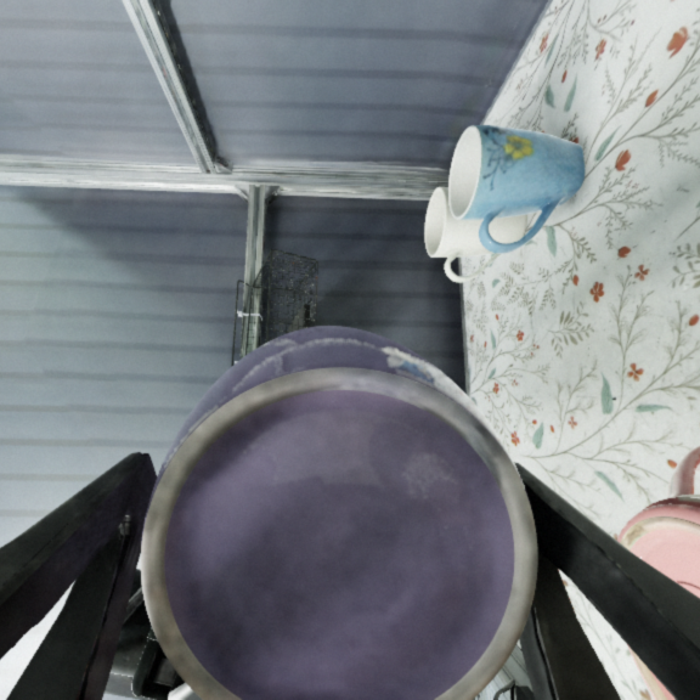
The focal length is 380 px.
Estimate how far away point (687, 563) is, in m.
0.129
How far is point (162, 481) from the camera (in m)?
0.067
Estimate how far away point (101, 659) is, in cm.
7.9
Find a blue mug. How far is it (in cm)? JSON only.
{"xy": [513, 180], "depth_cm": 33.7}
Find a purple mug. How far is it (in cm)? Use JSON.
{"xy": [337, 512], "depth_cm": 7.0}
